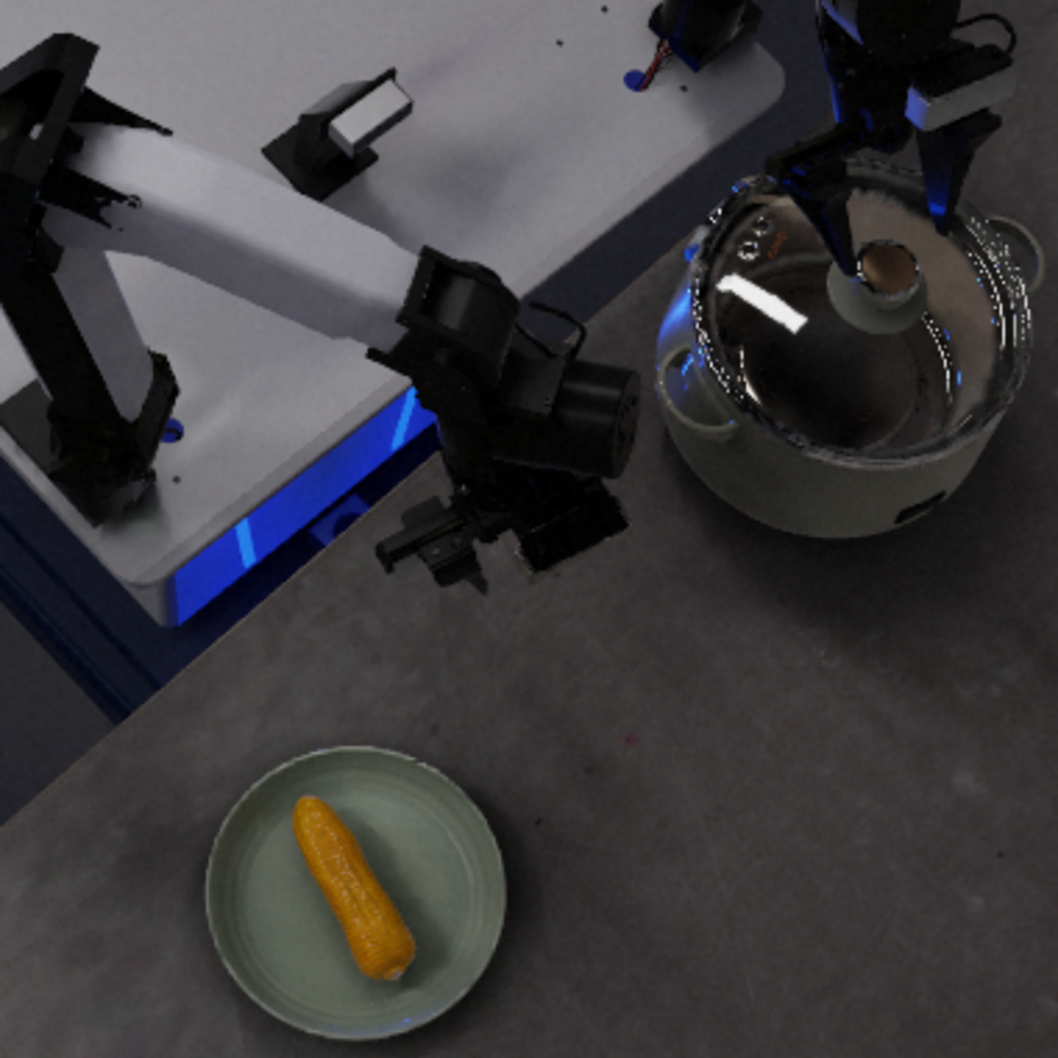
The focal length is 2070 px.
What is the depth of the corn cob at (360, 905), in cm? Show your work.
True size ~ 13.2 cm
Edges: (305, 796), (397, 976)
Apparent size = sqrt((397 - 305)**2 + (976 - 796)**2) = 202 px
Depth = focal length * true size / apparent size = 2070 * 13.2 / 202 = 135.3 cm
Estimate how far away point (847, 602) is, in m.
1.491
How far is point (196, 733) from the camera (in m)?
1.397
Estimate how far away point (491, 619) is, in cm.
145.2
